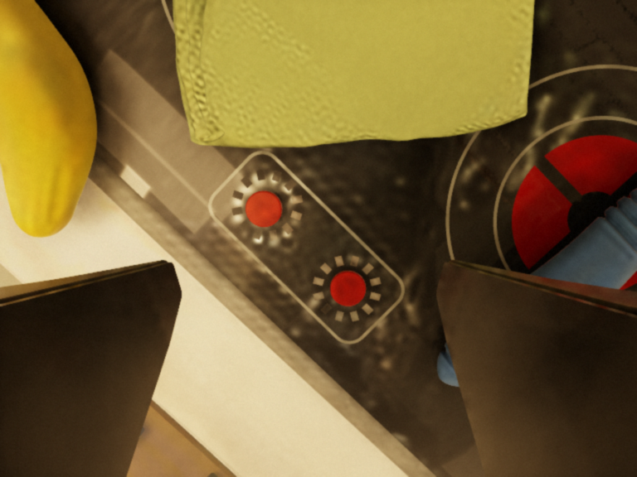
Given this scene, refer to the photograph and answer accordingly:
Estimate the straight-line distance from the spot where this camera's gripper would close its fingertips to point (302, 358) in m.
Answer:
0.061

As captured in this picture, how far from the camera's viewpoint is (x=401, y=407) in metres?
0.166

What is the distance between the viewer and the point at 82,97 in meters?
0.142

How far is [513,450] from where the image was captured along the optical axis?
0.246ft

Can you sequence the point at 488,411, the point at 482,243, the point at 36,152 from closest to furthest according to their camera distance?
the point at 488,411 < the point at 36,152 < the point at 482,243

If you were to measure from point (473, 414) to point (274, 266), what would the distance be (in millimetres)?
84

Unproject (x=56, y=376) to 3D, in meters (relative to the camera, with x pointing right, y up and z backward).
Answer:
(-0.034, -0.018, -0.064)

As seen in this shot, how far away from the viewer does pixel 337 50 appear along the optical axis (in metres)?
0.142

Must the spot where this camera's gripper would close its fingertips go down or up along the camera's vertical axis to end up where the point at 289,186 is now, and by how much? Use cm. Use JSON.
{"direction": "up", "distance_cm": 2.5}

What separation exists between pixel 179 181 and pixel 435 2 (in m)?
0.094

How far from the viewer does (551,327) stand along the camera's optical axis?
0.062m

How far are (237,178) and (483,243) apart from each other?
8.1 centimetres

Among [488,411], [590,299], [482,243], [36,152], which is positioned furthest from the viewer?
[482,243]

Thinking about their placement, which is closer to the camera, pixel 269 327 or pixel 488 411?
pixel 488 411

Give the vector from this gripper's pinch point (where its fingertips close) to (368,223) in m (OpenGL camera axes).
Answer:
(0.018, 0.014, -0.044)

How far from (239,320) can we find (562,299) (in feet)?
0.410

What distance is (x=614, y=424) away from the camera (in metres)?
0.050

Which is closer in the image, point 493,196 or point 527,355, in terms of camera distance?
point 527,355

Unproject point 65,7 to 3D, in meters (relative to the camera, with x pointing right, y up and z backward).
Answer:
(-0.078, 0.071, -0.151)

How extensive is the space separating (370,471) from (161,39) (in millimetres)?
161

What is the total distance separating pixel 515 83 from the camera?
5.60 inches

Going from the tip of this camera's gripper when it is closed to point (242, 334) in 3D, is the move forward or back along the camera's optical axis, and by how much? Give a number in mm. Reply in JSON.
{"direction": "forward", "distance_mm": 56}

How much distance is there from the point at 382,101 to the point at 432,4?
30mm

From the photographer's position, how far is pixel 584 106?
0.148 meters

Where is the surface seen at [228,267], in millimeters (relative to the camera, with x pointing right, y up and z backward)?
(-30, -9, -161)

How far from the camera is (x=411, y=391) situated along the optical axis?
0.165 m
